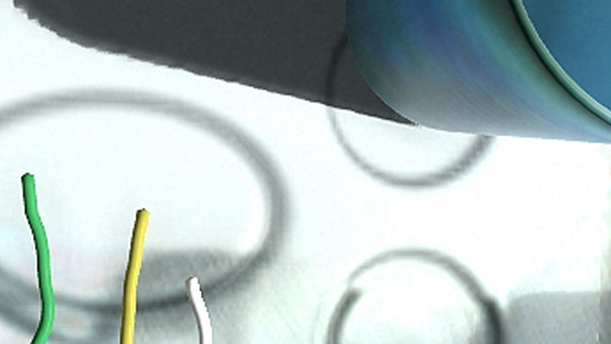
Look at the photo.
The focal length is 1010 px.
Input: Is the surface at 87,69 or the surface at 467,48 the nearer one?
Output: surface at 467,48
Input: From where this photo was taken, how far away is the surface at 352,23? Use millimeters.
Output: 234
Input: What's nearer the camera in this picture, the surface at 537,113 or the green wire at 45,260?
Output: surface at 537,113
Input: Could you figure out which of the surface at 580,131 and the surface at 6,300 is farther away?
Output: surface at 6,300
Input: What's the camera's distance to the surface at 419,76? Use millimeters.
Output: 208
